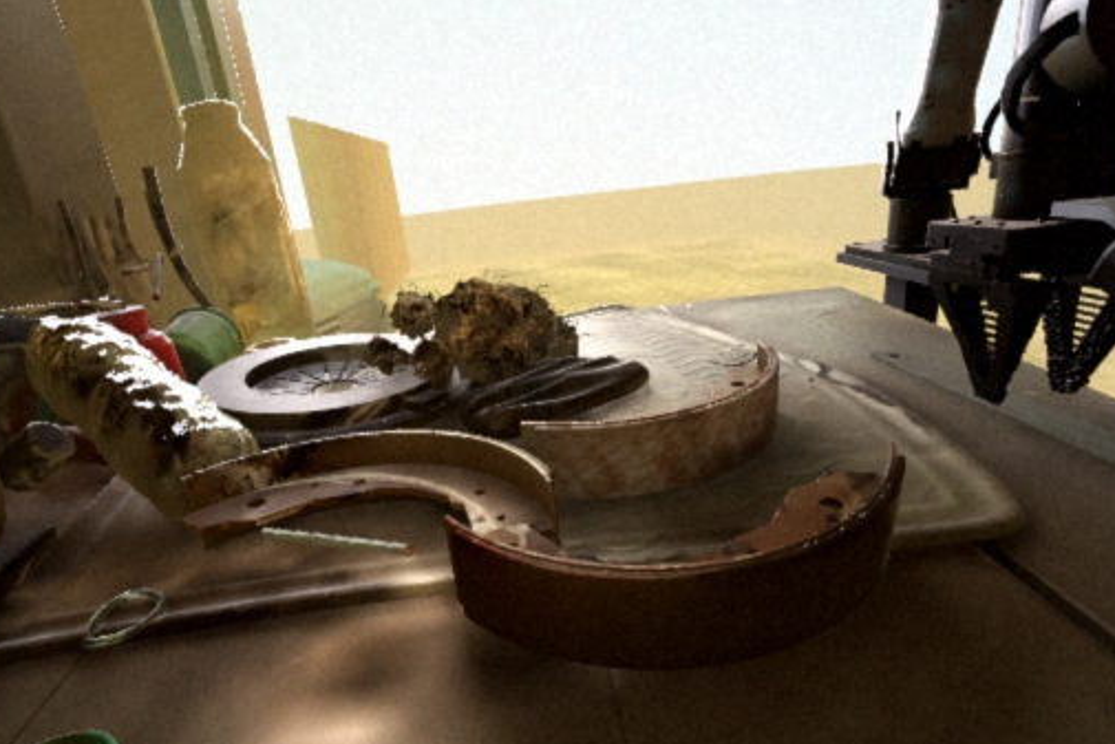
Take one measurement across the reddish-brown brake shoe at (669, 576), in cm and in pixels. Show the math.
True size ≈ 15.8 cm
Opposite edges: (463, 610), (891, 540)
Apparent size = √((891 − 463)² + (610 − 540)²) = 434 px
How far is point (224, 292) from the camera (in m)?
0.669
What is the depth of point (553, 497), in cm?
27.0
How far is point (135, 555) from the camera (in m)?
0.332
